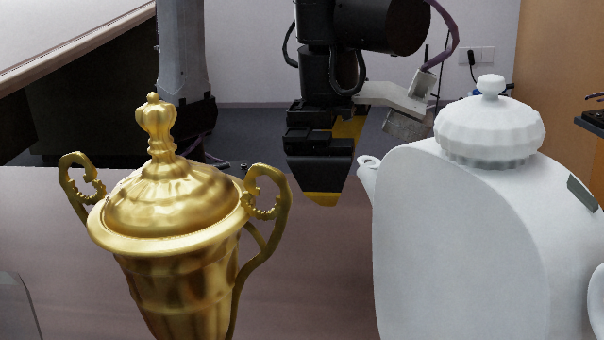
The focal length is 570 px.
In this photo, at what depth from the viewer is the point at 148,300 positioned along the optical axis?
296 millimetres

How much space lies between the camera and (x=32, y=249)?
28.71 inches

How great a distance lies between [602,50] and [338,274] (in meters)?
1.38

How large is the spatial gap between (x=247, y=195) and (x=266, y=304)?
13.52 inches

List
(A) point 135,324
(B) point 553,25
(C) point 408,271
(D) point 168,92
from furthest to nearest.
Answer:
(B) point 553,25 > (D) point 168,92 > (A) point 135,324 > (C) point 408,271

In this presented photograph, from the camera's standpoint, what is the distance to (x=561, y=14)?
2.04 m

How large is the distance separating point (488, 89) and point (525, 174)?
4.5 centimetres

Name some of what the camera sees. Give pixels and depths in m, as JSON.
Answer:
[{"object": "gold trophy", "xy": [185, 253], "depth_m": 0.274}]

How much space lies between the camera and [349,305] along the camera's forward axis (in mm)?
595

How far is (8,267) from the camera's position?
0.69 meters

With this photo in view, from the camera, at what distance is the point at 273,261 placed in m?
0.68

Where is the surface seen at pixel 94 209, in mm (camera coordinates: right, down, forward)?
(-110, 21, 303)

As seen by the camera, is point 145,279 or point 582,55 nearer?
point 145,279

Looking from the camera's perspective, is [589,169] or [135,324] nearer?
[135,324]

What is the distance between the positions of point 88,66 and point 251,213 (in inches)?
86.41

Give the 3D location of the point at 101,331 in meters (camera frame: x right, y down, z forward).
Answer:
(-0.205, 0.165, 0.580)

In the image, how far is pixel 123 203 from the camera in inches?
11.04

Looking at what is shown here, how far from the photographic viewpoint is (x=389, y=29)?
0.44m
